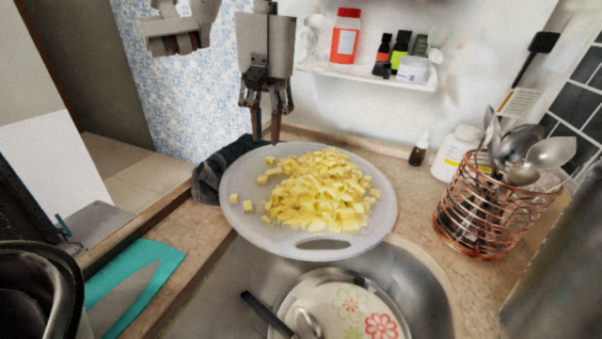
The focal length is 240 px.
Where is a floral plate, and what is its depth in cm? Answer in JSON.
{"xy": [352, 298], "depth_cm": 40.1}
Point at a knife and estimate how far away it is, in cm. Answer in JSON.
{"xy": [119, 299], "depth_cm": 25.9}
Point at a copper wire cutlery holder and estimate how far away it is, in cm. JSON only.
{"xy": [468, 236], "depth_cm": 36.9}
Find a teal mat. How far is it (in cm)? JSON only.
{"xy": [145, 251], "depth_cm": 31.3}
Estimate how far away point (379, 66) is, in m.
0.520
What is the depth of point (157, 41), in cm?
49.3
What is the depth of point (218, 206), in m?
0.396
